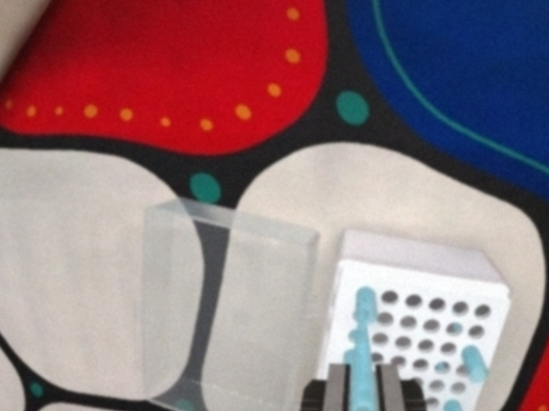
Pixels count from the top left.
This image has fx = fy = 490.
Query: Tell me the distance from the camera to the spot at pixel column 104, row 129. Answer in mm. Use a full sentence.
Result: The image puts the spot at pixel column 104, row 129 at a depth of 268 mm.
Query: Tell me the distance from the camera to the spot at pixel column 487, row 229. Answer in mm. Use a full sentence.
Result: The image puts the spot at pixel column 487, row 229 at a depth of 246 mm.
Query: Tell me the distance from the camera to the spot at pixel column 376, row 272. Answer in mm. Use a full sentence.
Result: The image puts the spot at pixel column 376, row 272 at a depth of 206 mm.
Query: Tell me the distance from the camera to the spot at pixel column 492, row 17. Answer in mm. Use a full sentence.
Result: The image puts the spot at pixel column 492, row 17 at a depth of 218 mm.
